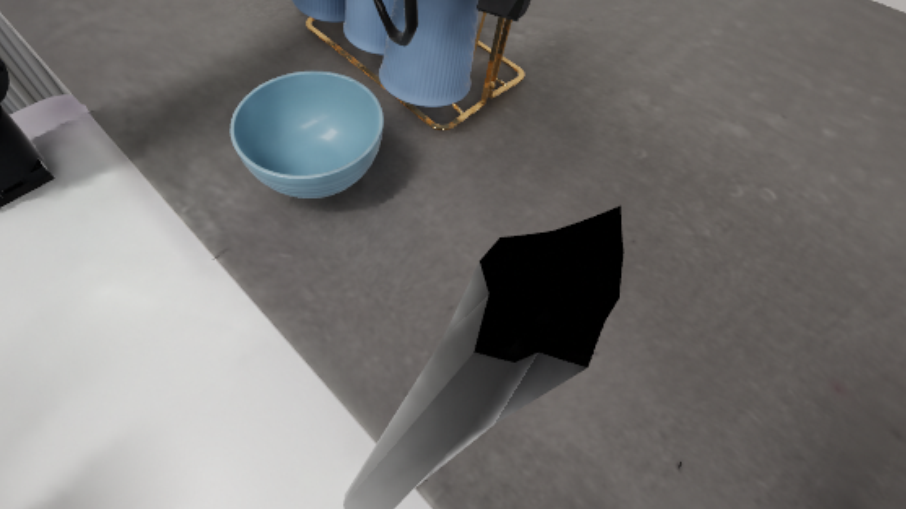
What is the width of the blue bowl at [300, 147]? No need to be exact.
5 inches
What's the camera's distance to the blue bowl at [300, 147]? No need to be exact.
17 inches
